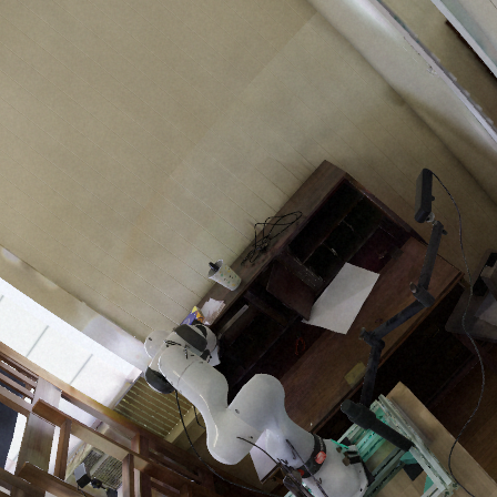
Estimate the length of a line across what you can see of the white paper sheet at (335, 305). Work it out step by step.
Actual span: about 27.0 cm
Edges: (323, 327), (358, 267)
Span in pixels = sqrt((358 - 323)^2 + (327 - 267)^2) = 69 px
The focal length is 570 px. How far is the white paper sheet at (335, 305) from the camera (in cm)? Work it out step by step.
Distance from the camera = focal length * actual span / span in pixels = 570 * 27.0 / 69 = 223.0 cm
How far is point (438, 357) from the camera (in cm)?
228.4
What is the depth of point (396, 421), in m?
1.502
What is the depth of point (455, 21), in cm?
126.3
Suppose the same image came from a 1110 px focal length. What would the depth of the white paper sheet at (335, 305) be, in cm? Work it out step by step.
Distance from the camera = focal length * actual span / span in pixels = 1110 * 27.0 / 69 = 434.3 cm
